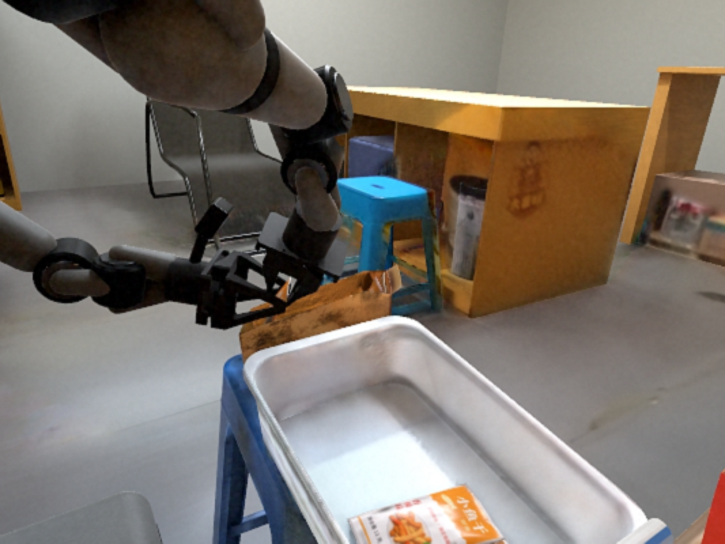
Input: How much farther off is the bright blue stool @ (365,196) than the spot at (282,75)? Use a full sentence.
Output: How much farther the bright blue stool @ (365,196) is than the spot at (282,75) from the camera: 127.9cm.
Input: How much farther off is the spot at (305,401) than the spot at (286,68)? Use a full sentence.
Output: How much farther the spot at (305,401) is than the spot at (286,68) from the camera: 21.2cm.
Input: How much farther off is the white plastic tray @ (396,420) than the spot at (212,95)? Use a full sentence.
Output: How much farther the white plastic tray @ (396,420) is than the spot at (212,95) from the camera: 26.8cm.
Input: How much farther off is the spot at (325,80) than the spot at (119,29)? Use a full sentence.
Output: How much farther the spot at (325,80) is than the spot at (119,29) from the camera: 20.5cm.
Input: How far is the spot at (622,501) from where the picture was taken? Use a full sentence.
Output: The z-distance from the camera to the spot at (622,501) is 38.1cm.
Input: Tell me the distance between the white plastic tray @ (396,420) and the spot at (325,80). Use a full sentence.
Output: The estimated distance from the spot at (325,80) to the white plastic tray @ (396,420) is 35.6cm.
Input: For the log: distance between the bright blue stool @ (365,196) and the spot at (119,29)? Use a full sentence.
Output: Taking depth into account, the bright blue stool @ (365,196) and the spot at (119,29) are 138.8cm apart.
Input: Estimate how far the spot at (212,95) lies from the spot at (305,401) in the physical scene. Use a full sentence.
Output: The straight-line distance between the spot at (305,401) and the spot at (212,95) is 36.6cm.
